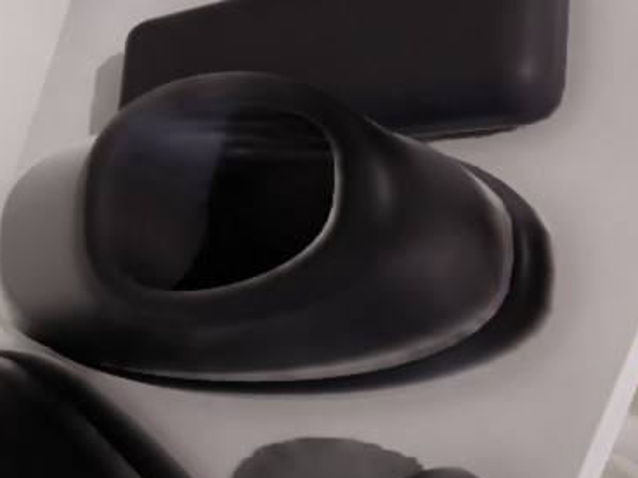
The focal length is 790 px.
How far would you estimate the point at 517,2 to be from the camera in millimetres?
204

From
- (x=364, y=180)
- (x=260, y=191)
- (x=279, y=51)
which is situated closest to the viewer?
(x=364, y=180)

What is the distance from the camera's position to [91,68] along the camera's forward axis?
366 mm

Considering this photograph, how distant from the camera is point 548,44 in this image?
20.5 cm

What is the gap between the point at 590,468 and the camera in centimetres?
20.5

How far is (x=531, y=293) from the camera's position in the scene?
0.601 feet

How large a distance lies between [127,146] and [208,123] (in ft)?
0.09

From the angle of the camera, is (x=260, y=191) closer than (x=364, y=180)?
No

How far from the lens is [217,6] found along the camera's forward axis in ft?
0.91

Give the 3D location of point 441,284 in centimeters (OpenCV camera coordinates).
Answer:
(2.7, 1.0, 17.4)

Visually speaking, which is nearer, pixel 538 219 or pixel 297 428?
pixel 538 219

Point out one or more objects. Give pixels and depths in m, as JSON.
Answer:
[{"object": "shoe", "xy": [356, 286], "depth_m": 0.173}]

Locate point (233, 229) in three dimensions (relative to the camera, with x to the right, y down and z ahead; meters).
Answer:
(-0.025, -0.003, 0.239)

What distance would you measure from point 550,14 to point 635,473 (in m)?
0.97

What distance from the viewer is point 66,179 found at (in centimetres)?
26.0

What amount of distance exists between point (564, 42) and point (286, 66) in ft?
0.28

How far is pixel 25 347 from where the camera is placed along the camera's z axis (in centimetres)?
36.3
